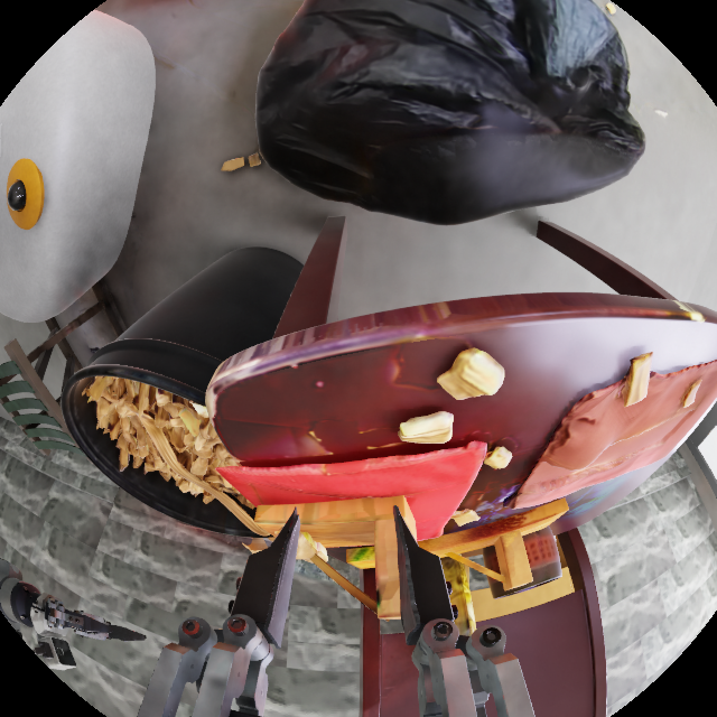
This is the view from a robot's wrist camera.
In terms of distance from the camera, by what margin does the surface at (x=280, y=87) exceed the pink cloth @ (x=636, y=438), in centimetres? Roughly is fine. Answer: 8 centimetres
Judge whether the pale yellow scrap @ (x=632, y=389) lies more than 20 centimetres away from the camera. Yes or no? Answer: No
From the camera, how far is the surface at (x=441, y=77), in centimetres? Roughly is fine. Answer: 18 centimetres
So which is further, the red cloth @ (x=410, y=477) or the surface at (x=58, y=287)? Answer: The surface at (x=58, y=287)
